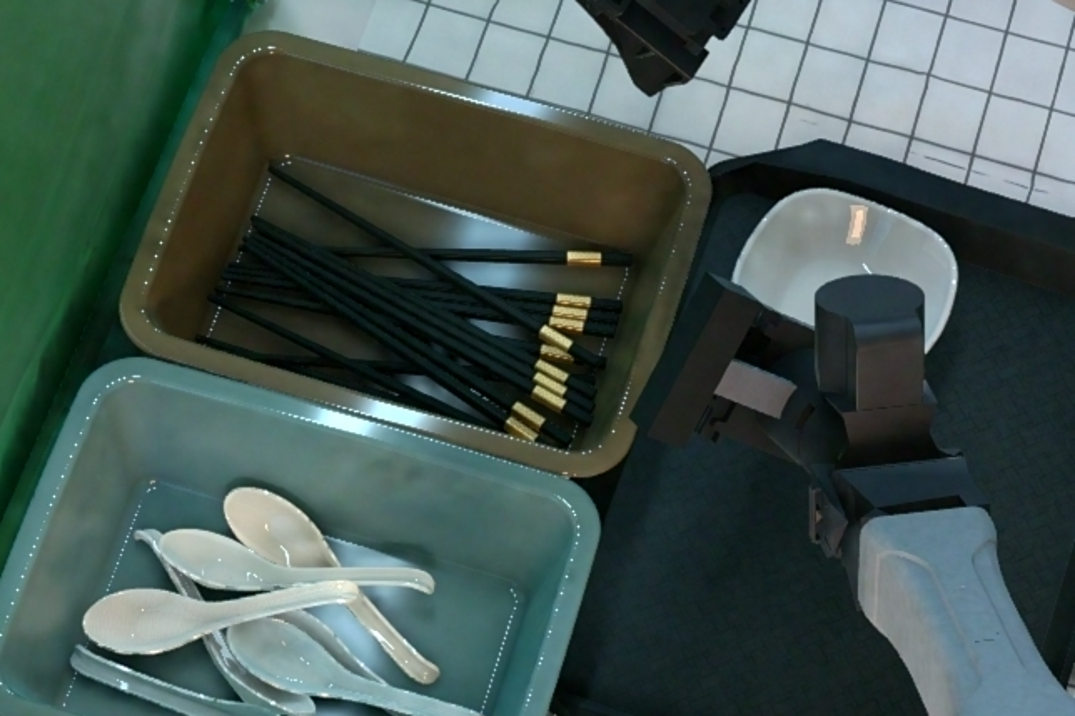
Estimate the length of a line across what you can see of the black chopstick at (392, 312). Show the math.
True size ≈ 23.9 cm
Endpoints: (252, 234), (590, 422)
Size in pixels = √((590 − 252)² + (422 − 234)²) = 387 px
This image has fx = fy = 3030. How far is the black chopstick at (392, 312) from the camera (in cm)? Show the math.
Depth = focal length × true size ÷ size in pixels = 3030 × 23.9 ÷ 387 = 187.1 cm
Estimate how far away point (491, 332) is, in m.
1.829
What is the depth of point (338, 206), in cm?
185.1
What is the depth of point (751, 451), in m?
1.801
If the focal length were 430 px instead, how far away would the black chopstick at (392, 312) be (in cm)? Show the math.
Depth = focal length × true size ÷ size in pixels = 430 × 23.9 ÷ 387 = 26.6 cm
